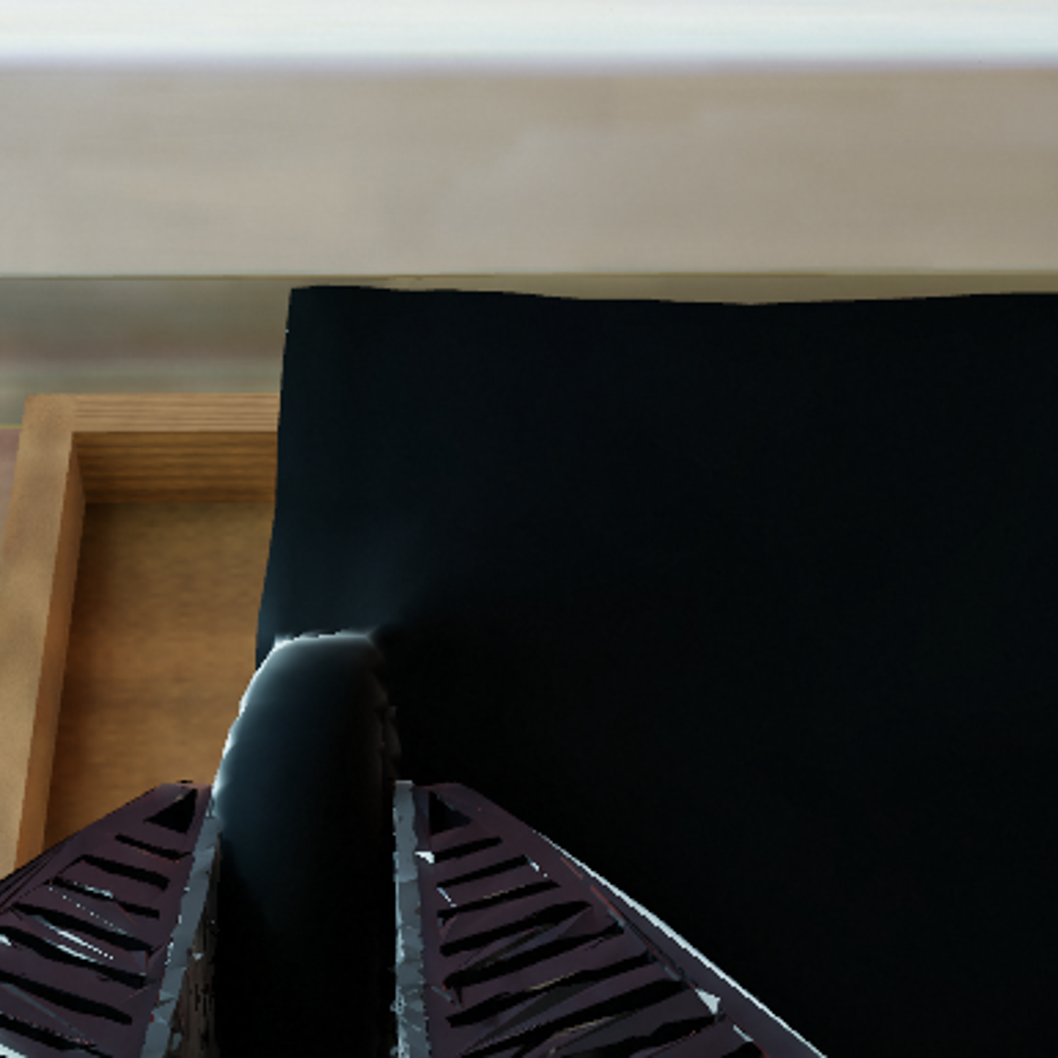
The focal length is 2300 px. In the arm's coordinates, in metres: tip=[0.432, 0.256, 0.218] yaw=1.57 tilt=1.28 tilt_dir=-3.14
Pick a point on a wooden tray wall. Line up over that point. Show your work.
Wooden tray wall: pixel (163, 468)
Going straight down, the gripper lands: below the image
Offset right in the image ≈ -0.035 m
Offset up in the image ≈ 0.153 m
Image right, in the arm's axes = (cos(yaw), sin(yaw)) = (cos(1.57), sin(1.57)) = (0.001, 1.000)
Image up, in the arm's axes = (-sin(yaw), cos(yaw)) = (-1.000, 0.001)
Move = offset right × image right + offset up × image up = -0.035 × (0.001, 1.000) + 0.153 × (-1.000, 0.001) = (-0.153, -0.035) m
Goal = tip + move = (0.432, 0.256) + (-0.153, -0.035) = (0.279, 0.221) m
Length of the move = √((-0.153)² + (-0.035)²) = 0.157 m
Lined up to begin with (within 0.02 m)? 0.157 ≥ 0.02, so no
